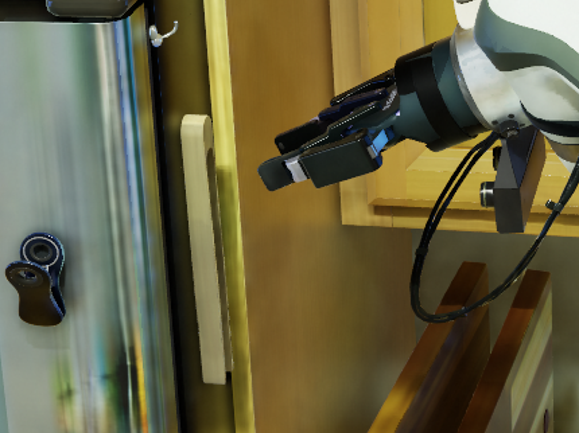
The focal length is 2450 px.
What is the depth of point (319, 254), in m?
2.20
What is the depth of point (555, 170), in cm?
216.0
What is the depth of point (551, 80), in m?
1.58
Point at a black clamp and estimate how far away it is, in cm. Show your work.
Position in the image: (38, 277)
Opposite edges: (34, 232), (36, 325)
Span in the image = sqrt((36 - 34)^2 + (325 - 232)^2) = 93 px
Physical span ≈ 6.8 cm
Depth = focal length * physical span / span in the image = 2450 * 6.8 / 93 = 179.1 cm
